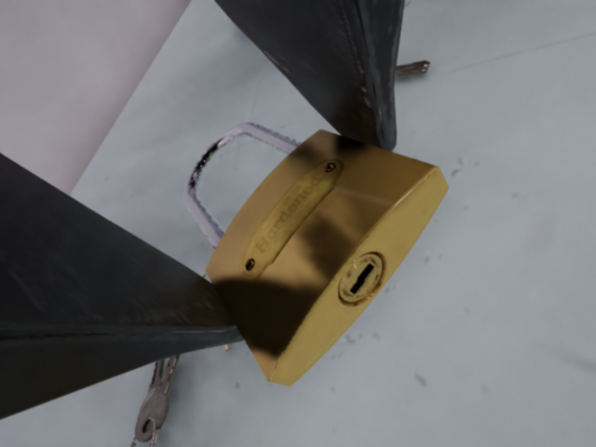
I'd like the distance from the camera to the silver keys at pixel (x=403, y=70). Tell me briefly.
It's roughly 168 mm from the lens.
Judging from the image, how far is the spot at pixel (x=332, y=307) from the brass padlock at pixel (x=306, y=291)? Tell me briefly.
Just about 7 mm.
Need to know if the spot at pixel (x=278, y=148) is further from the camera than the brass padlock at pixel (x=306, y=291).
yes
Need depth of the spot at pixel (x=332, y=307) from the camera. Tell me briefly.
Close to 68 mm.
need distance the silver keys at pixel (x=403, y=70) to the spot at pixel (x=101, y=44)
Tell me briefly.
roughly 586 mm
